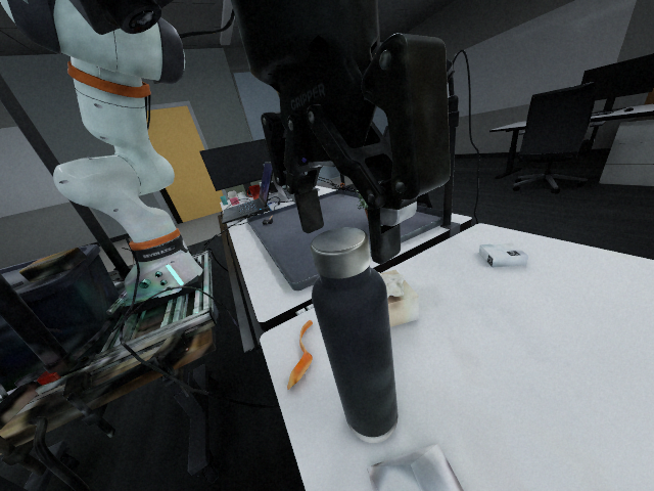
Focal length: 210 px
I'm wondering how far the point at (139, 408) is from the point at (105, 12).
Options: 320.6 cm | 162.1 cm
162.1 cm
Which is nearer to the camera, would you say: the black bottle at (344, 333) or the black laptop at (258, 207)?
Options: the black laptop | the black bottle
the black bottle
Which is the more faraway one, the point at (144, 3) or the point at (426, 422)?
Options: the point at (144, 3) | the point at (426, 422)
the point at (426, 422)
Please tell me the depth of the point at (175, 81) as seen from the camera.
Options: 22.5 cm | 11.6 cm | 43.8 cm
43.8 cm
